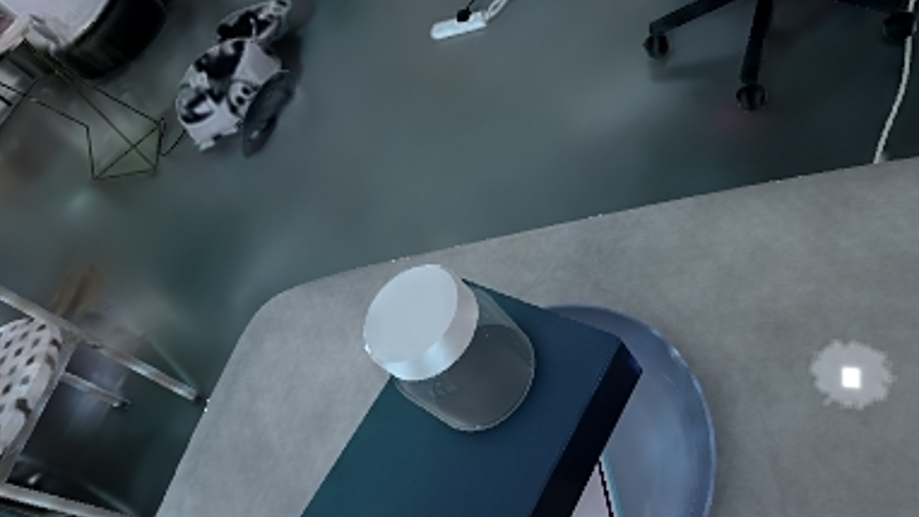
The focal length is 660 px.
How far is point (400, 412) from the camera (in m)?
0.464
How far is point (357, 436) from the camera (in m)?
0.468
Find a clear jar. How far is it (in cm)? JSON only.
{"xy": [504, 378], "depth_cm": 40.1}
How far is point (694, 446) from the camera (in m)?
0.467
